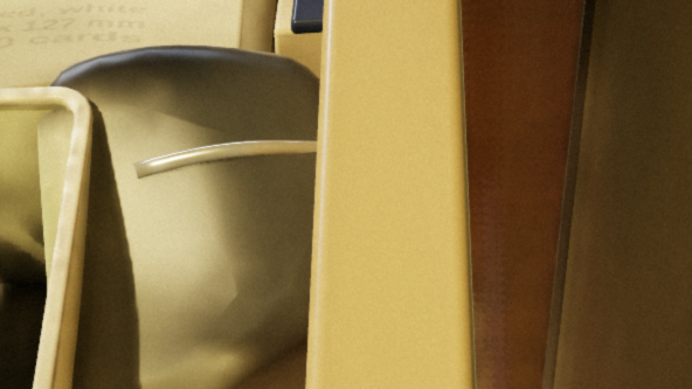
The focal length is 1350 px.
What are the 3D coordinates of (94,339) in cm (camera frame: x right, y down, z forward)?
(-4.0, 2.3, 21.3)

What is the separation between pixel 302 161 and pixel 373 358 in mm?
126

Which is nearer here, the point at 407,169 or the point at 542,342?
the point at 407,169

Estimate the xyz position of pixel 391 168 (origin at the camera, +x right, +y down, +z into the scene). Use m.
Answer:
(0.004, -0.002, 0.107)

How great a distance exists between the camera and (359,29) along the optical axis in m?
0.116

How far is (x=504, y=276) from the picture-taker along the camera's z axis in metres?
0.533

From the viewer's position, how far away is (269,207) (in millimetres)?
217

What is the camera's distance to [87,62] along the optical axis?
231mm

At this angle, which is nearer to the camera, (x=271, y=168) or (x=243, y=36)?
(x=271, y=168)

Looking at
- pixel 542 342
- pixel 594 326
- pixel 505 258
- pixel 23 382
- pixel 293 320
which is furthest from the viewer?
pixel 542 342

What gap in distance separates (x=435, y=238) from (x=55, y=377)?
105mm

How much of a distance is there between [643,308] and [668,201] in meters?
0.049

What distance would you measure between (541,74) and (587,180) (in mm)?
53

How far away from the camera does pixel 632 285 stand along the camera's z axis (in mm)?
364

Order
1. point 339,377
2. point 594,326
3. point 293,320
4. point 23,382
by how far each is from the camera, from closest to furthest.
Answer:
point 339,377, point 293,320, point 23,382, point 594,326

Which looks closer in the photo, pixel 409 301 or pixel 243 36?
pixel 409 301

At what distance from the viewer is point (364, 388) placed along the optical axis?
0.095 meters

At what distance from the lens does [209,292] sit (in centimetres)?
21.3

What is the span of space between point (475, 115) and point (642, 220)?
0.396 ft

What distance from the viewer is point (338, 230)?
4.06 inches

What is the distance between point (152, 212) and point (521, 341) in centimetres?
37.2

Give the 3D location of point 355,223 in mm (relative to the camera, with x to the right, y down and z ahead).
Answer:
(1, 2, 103)

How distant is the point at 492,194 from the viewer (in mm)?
491
